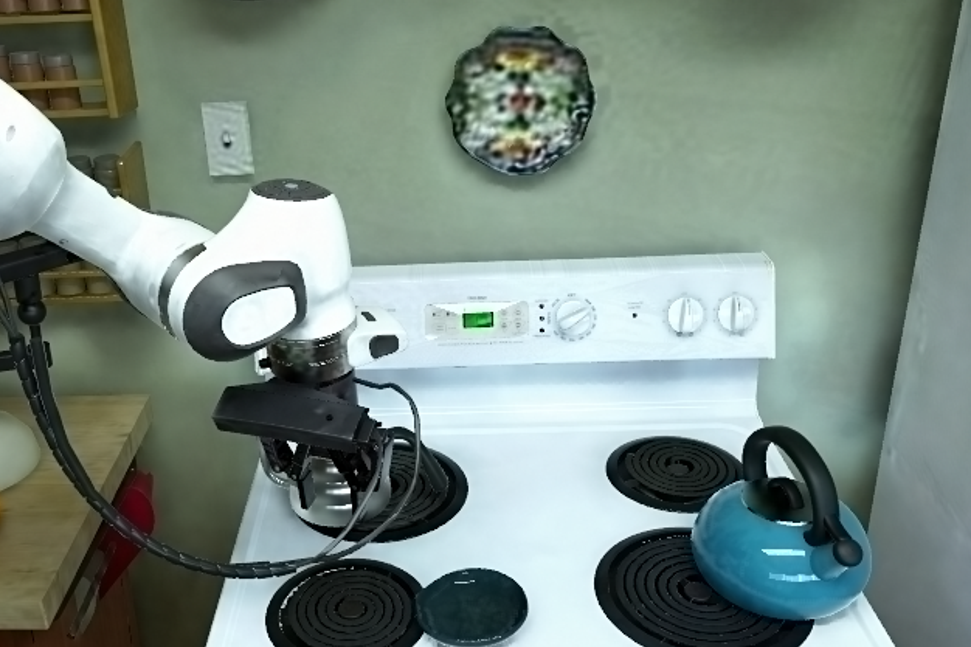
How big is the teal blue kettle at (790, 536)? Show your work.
Actual span: about 17.9 cm
Edges: (743, 608), (831, 474)
Apparent span = sqrt((831 - 743)^2 + (608 - 474)^2) = 160 px
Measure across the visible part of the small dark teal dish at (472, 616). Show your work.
Actual span: about 13.0 cm
Edges: (414, 608), (528, 608)
Apparent span = 528 - 414 = 114 px
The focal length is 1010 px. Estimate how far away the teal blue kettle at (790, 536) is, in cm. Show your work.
Depth = focal length * actual span / apparent span = 1010 * 17.9 / 160 = 113.0 cm
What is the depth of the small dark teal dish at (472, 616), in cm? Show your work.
Depth = focal length * actual span / apparent span = 1010 * 13.0 / 114 = 115.2 cm
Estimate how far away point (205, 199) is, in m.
1.580
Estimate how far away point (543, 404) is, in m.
1.562
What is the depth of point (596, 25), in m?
1.459
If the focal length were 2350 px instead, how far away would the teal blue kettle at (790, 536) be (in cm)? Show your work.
Depth = focal length * actual span / apparent span = 2350 * 17.9 / 160 = 262.9 cm
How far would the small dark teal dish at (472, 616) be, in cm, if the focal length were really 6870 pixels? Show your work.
Depth = focal length * actual span / apparent span = 6870 * 13.0 / 114 = 783.4 cm
